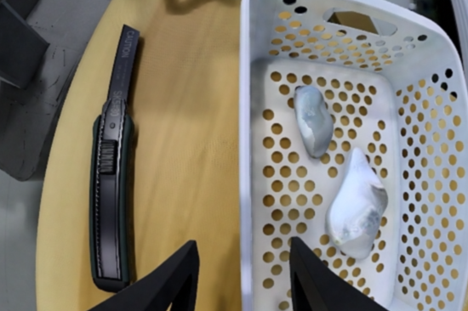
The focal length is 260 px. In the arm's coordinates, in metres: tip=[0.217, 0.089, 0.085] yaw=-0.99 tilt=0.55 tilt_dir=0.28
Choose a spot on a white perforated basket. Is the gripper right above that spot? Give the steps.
White perforated basket: pixel (259, 8)
Spot straight below the gripper: (241, 246)
Error right in the picture ≈ 0.013 m
Error up in the picture ≈ 0.140 m
Picture right, in the arm's axes = (cos(yaw), sin(yaw)) = (cos(-0.99), sin(-0.99)) = (0.549, -0.836)
Picture up, in the arm's axes = (-sin(yaw), cos(yaw)) = (0.836, 0.549)
Move = error right * picture right + error up * picture up = 0.013 * (0.549, -0.836) + 0.140 * (0.836, 0.549) = (0.124, 0.066) m
Target = tip + move = (0.217, 0.089) + (0.124, 0.066) = (0.341, 0.155) m
Distance to move = sqrt(0.124^2 + 0.066^2) = 0.140 m
Lined up (within 0.02 m)? 0.140 >= 0.02, so no
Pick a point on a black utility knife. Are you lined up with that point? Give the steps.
Black utility knife: pixel (107, 240)
Spot straight below the gripper: (241, 246)
Error right in the picture ≈ -0.096 m
Error up in the picture ≈ -0.016 m, after correcting for the viewing angle (in raw pixels, the point is above the landing spot)
Picture right, in the arm's axes = (cos(yaw), sin(yaw)) = (cos(-0.99), sin(-0.99)) = (0.549, -0.836)
Picture up, in the arm's axes = (-sin(yaw), cos(yaw)) = (0.836, 0.549)
Move = error right * picture right + error up * picture up = -0.096 * (0.549, -0.836) + (-0.016) * (0.836, 0.549) = (-0.066, 0.071) m
Target = tip + move = (0.217, 0.089) + (-0.066, 0.071) = (0.151, 0.160) m
Distance to move = sqrt((-0.066)^2 + 0.071^2) = 0.097 m
Lined up (within 0.02 m)? 0.097 >= 0.02, so no
